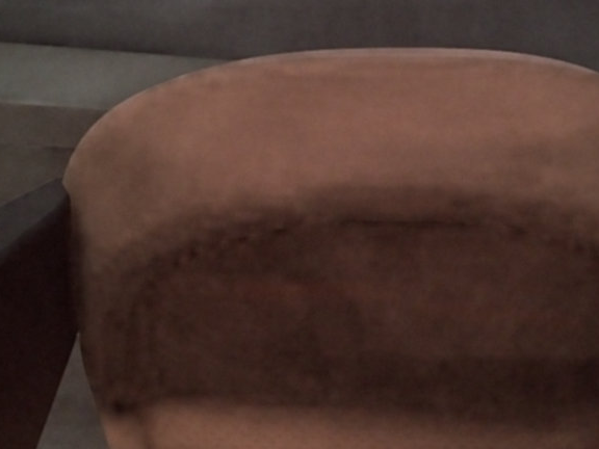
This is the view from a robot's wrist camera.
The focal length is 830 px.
| the point at (358, 33) minus the point at (337, 96) depth | 4.3 centimeters |
| the point at (210, 1) depth from viewpoint | 11.9 centimeters |
| camera range to the point at (295, 165) | 7.9 centimeters |
| proximity winner the point at (519, 253) vs the point at (82, 5) | the point at (519, 253) |
